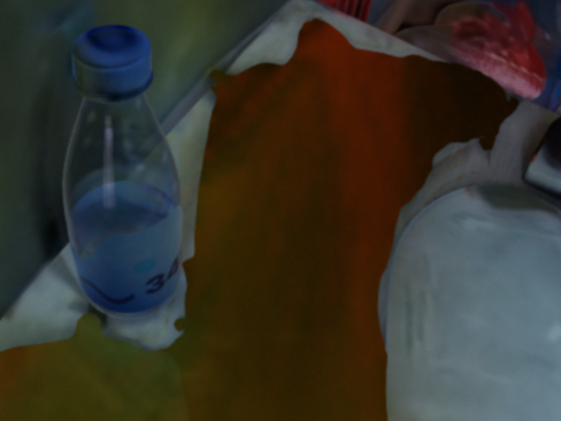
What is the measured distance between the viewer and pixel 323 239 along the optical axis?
1.183ft

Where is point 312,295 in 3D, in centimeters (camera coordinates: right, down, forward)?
(1.8, 4.9, 33.6)

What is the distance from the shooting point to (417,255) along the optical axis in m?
0.355

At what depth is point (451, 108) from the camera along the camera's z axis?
0.445 m

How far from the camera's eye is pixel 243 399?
29.3 centimetres

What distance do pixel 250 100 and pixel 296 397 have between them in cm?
21.7

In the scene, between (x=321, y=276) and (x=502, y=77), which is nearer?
(x=321, y=276)

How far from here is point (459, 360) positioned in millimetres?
305

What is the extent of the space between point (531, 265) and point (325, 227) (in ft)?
0.429

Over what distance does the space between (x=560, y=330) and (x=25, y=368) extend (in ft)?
0.954

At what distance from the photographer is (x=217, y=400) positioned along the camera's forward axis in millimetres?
290

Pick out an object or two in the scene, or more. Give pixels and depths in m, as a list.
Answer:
- water bottle [118, 234]: 0.251 m

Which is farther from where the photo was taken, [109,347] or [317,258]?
[317,258]

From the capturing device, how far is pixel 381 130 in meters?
0.422

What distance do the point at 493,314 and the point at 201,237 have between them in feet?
0.580

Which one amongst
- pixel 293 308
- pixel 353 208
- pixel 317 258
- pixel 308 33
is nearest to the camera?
pixel 293 308

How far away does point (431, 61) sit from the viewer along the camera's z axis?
47.7 cm

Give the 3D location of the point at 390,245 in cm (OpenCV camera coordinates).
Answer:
(6.9, 2.2, 36.4)
